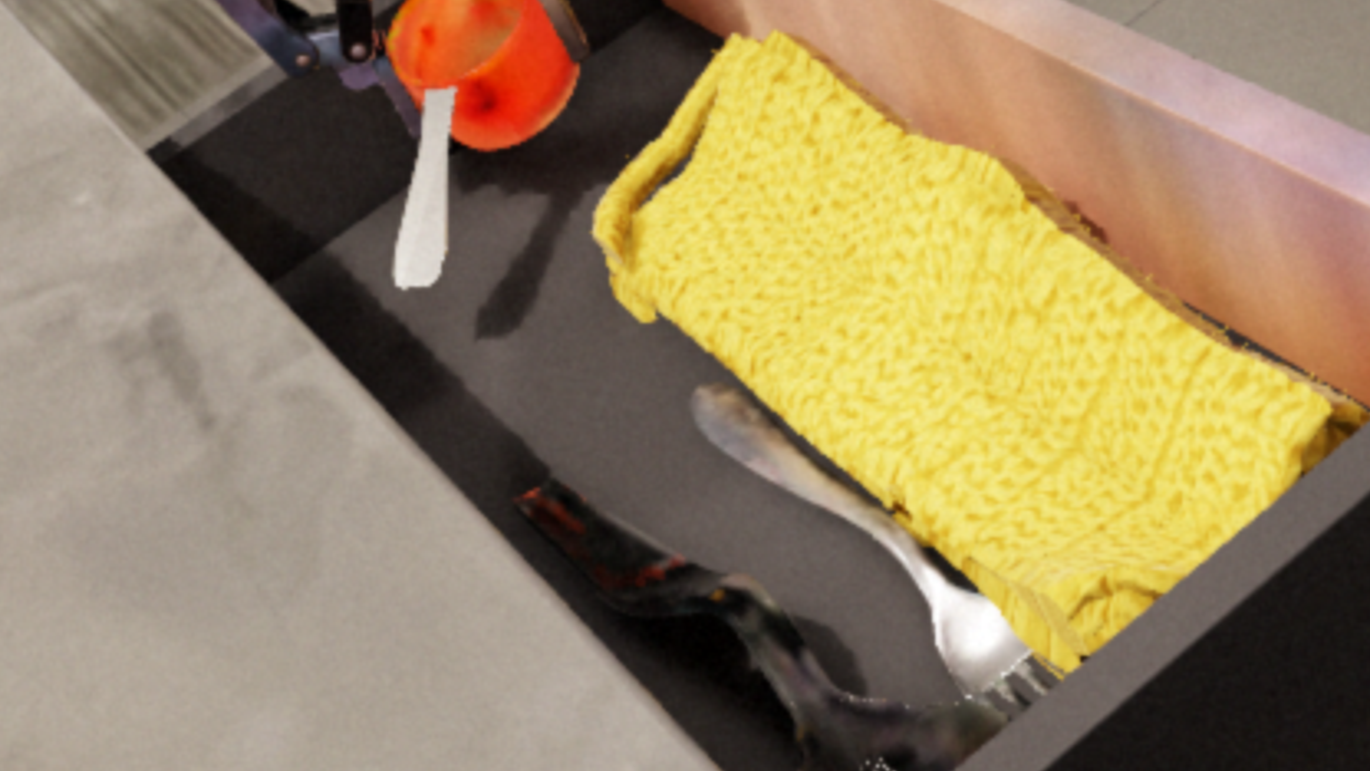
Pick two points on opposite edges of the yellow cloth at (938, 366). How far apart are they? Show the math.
True span ≈ 9.6 cm
Edges: (852, 474), (1065, 208)
Span in the image = √((1065 − 852)² + (474 − 208)²) = 341 px
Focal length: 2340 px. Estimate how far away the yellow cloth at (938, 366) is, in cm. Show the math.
Distance = focal length × true span ÷ span in the image = 2340 × 9.6 ÷ 341 = 65.9 cm
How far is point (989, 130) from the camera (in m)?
0.72
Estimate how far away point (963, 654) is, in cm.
60.5
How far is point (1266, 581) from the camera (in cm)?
50.1
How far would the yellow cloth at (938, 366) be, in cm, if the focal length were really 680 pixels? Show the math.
Distance = focal length × true span ÷ span in the image = 680 × 9.6 ÷ 341 = 19.1 cm
